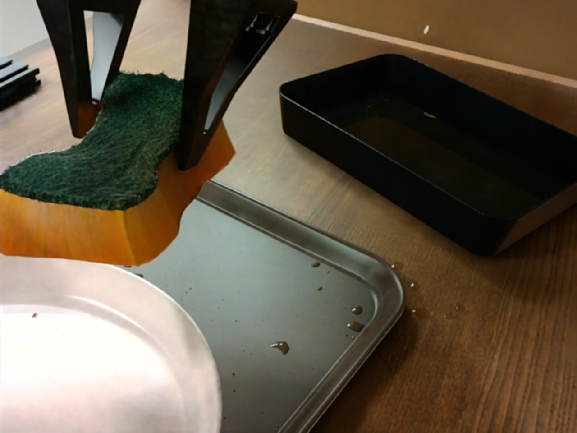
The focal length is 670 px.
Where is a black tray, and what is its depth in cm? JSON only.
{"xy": [439, 122], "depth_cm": 69.8}
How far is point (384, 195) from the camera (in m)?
0.581
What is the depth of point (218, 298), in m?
0.459
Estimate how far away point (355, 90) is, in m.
0.720
